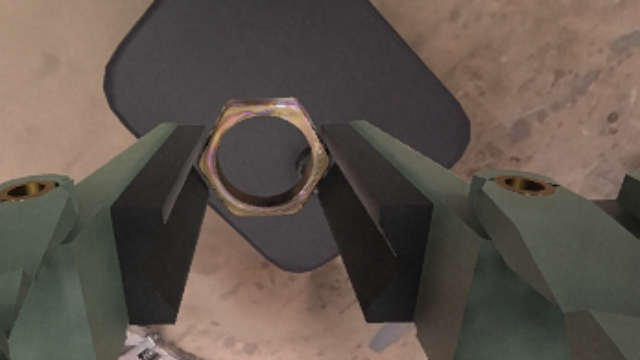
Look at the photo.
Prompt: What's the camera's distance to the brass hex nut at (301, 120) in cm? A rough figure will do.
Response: 9

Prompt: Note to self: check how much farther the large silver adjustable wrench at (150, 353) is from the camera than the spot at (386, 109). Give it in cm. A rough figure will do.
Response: 29

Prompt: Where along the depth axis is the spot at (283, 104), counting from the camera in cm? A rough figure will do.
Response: 9

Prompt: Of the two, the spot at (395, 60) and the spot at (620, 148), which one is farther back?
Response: spot at (620, 148)

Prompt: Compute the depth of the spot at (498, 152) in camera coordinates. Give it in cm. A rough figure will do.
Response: 53

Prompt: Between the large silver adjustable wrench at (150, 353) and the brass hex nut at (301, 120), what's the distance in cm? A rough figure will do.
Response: 59

